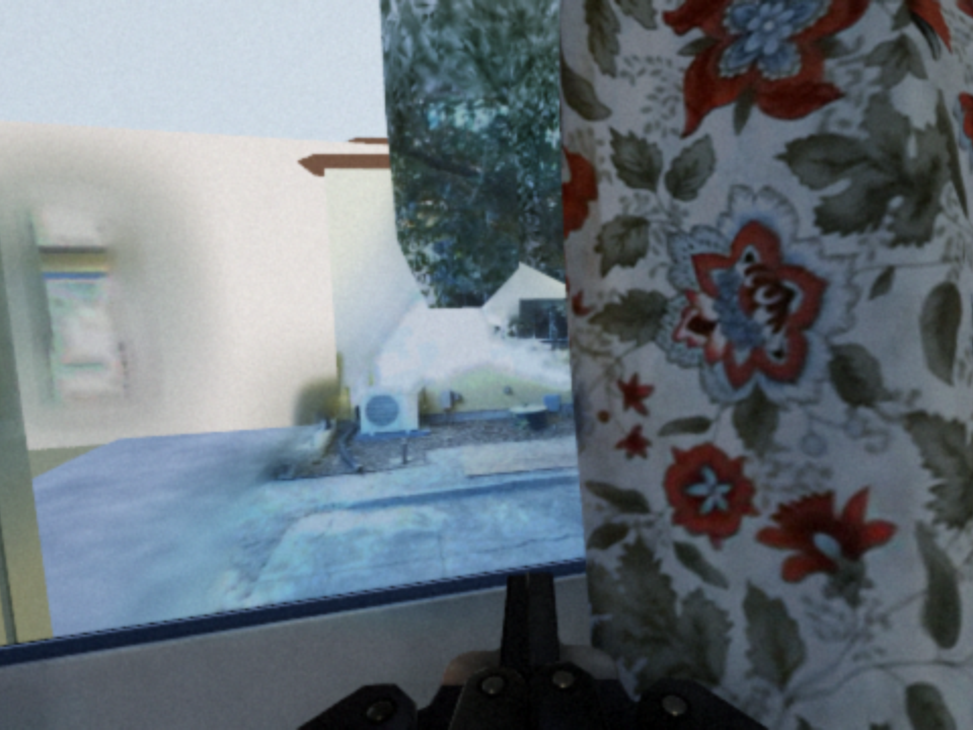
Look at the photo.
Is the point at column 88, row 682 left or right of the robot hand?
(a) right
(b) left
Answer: (b)
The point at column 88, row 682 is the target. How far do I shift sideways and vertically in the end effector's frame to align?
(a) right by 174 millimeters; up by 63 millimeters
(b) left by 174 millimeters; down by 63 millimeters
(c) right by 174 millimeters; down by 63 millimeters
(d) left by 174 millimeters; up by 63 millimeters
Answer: (b)
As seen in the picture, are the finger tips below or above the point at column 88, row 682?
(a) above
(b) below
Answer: (a)
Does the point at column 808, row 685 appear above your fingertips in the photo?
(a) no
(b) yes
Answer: (a)
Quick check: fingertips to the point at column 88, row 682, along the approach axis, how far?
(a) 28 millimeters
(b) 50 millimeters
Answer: (b)
